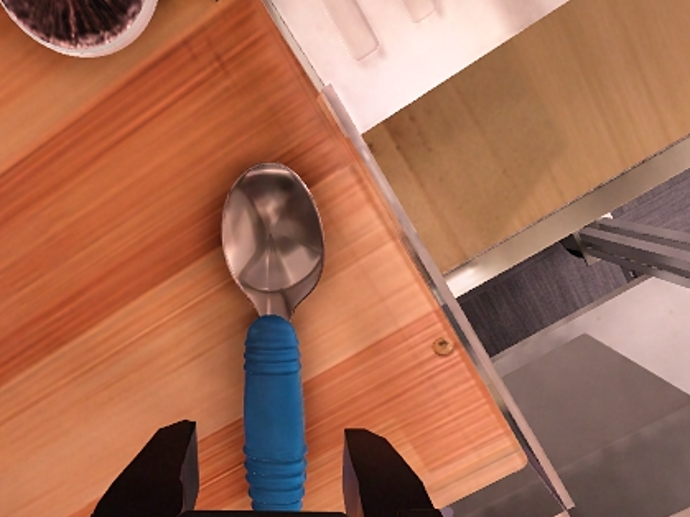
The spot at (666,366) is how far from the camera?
About 58.9 centimetres.
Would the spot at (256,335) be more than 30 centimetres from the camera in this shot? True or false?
False.
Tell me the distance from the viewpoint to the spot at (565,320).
About 56.6 centimetres.
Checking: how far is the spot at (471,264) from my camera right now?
About 24.8 centimetres.
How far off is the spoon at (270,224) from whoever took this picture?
About 14.8 centimetres.
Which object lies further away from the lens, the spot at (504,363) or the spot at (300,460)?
The spot at (504,363).
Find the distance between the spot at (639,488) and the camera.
About 43.2 centimetres.
